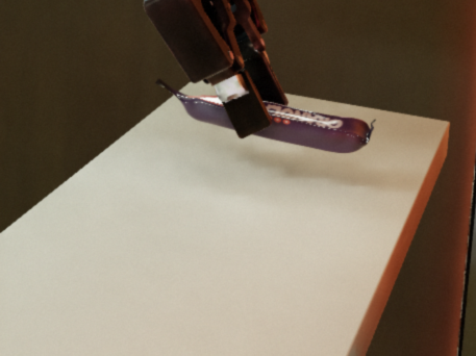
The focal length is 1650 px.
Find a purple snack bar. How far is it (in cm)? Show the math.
Position in the image: (296, 132)
Edge pixels: (271, 122), (369, 138)
Apparent size = sqrt((369 - 271)^2 + (138 - 122)^2) = 99 px
Physical size ≈ 6.0 cm
Distance = focal length * physical size / apparent size = 1650 * 6.0 / 99 = 100.0 cm
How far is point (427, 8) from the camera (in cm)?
139.8
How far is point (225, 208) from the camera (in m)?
0.928
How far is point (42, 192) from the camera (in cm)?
150.2
